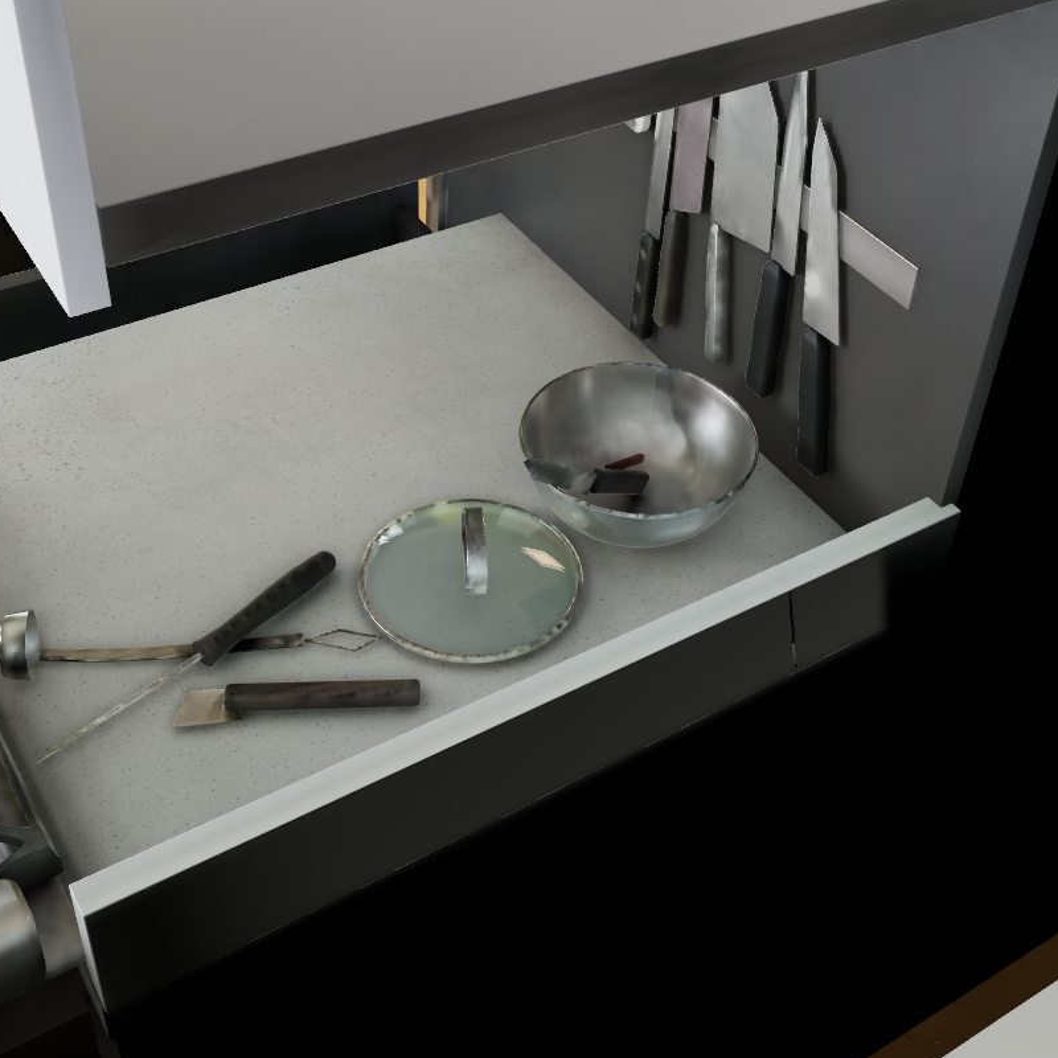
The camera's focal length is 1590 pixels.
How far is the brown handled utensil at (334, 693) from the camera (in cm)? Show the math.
True span: about 17.1 cm
Edge pixels: (180, 708), (420, 685)
Span in the image = sqrt((420 - 180)^2 + (708 - 685)^2) = 241 px
Depth = focal length * true span / span in the image = 1590 * 17.1 / 241 = 112.8 cm
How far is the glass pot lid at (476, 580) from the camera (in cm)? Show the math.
True span: about 17.4 cm
Edge pixels: (358, 580), (582, 580)
Span in the image = 582 - 358 = 224 px
Depth = focal length * true span / span in the image = 1590 * 17.4 / 224 = 123.5 cm
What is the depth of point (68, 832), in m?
1.051
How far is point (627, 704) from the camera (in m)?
1.090
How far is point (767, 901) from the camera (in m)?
1.418
